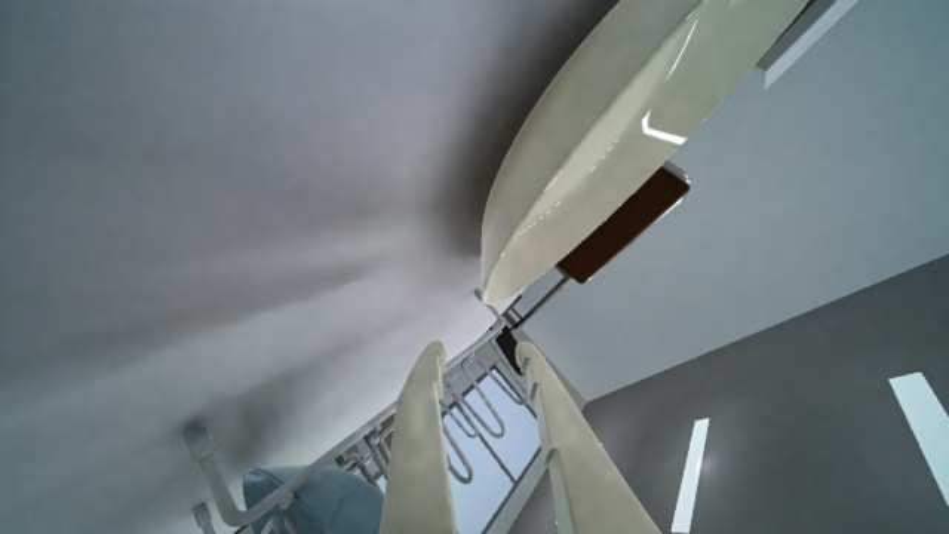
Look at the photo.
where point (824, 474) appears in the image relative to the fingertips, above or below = Below
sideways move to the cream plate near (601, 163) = Right: 9.5 centimeters
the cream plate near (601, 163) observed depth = 21.3 centimeters
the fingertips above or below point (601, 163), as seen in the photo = Below
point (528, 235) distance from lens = 21.1 centimeters
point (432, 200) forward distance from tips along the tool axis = 3.2 centimeters
